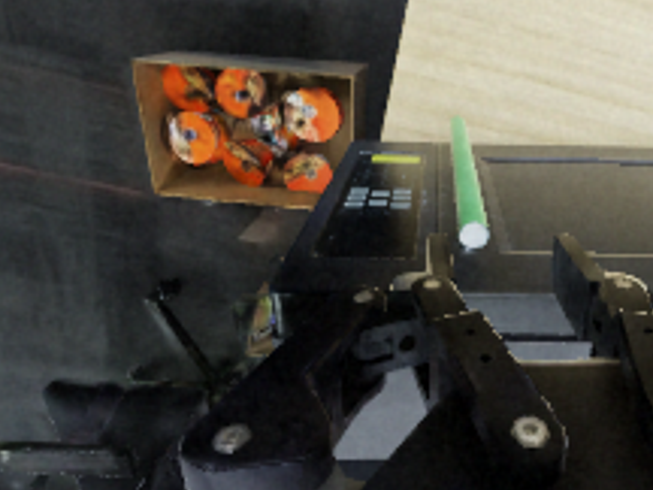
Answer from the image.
Q: For this image, is the spot at pixel [391, 482] less than 47 mm away from the camera?
A: No.
Q: What's the range from the camera to the spot at pixel [161, 25]? In mm, please. Reply in plain English.
A: The depth is 1325 mm.
Q: Tell me whether the spot at pixel [61, 101] is closer to the camera than the spot at pixel [379, 294].
A: No.
Q: how far apart the spot at pixel [86, 210] and the spot at pixel [412, 249]
In mm, please. Reply in plain English.
A: Around 1637 mm, point to point.
